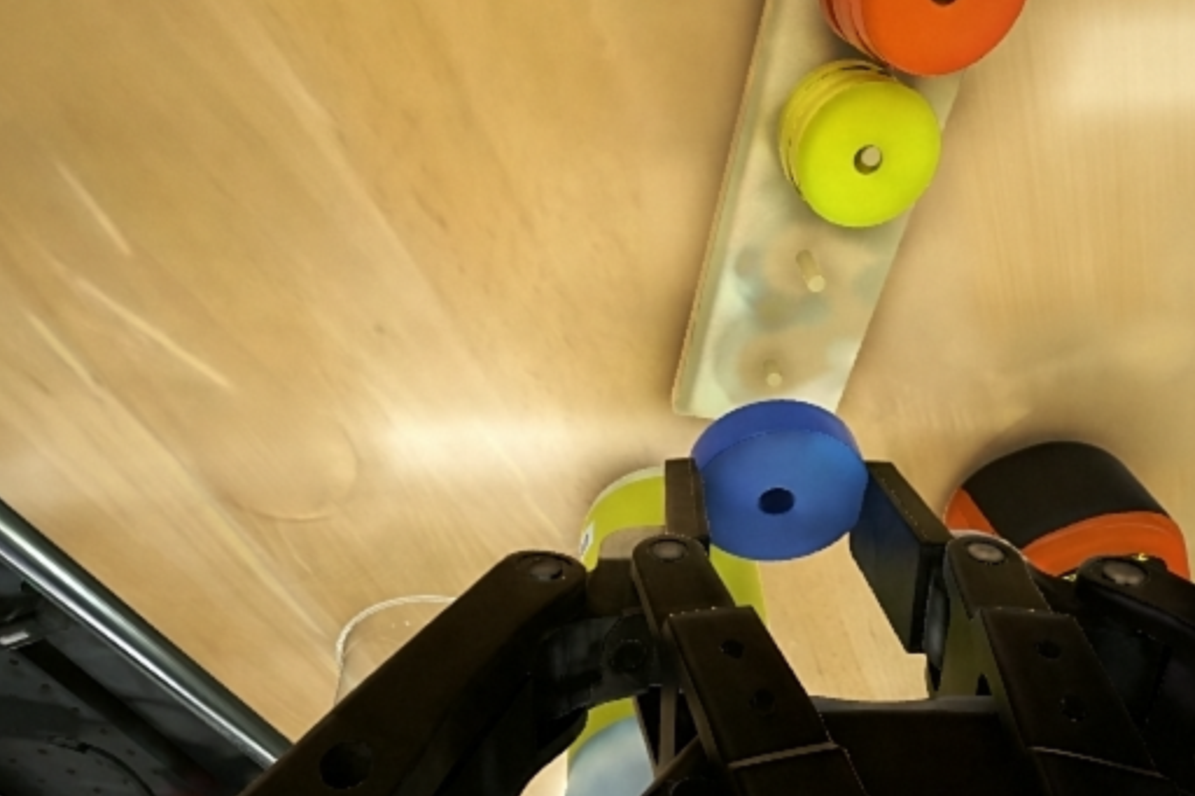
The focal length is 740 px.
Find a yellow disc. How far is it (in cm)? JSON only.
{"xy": [904, 180], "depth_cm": 19.4}
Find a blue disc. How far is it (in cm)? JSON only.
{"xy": [752, 454], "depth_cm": 14.5}
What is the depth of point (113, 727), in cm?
49.5
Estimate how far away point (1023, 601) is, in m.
0.10
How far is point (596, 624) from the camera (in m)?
0.10
